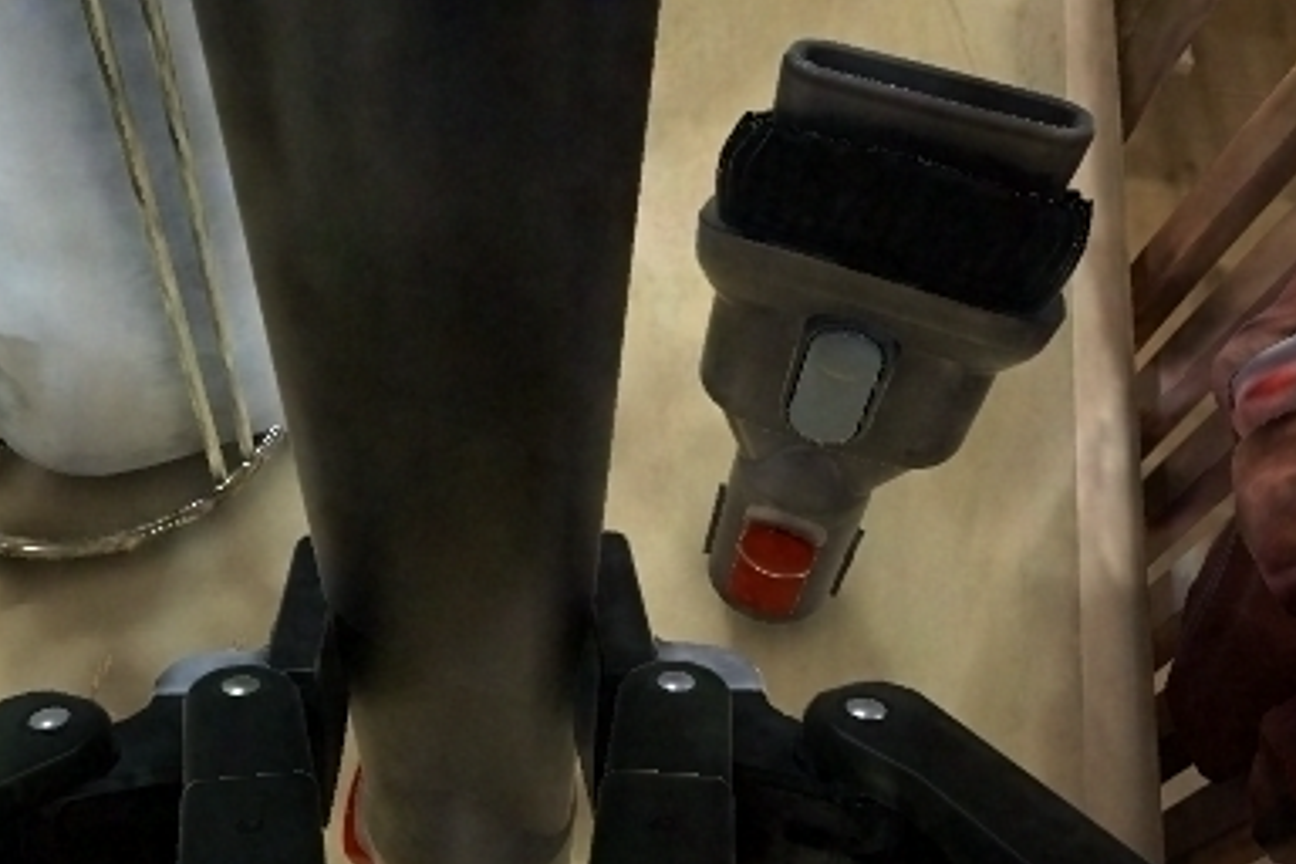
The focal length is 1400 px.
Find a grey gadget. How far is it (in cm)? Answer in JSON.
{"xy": [896, 335], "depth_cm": 27.7}
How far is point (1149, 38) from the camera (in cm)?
56.0
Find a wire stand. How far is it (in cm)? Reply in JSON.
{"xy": [254, 464], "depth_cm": 39.3}
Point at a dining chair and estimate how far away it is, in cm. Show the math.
Position in the image: (1155, 298)
Edge pixels: (1210, 165), (1261, 210)
Size in the image = sqrt((1261 - 1210)^2 + (210 - 165)^2) = 68 px
Real size ≈ 2.4 cm
Depth = focal length * real size / size in the image = 1400 * 2.4 / 68 = 49.4 cm
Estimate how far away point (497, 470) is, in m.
0.131
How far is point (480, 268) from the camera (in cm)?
10.9
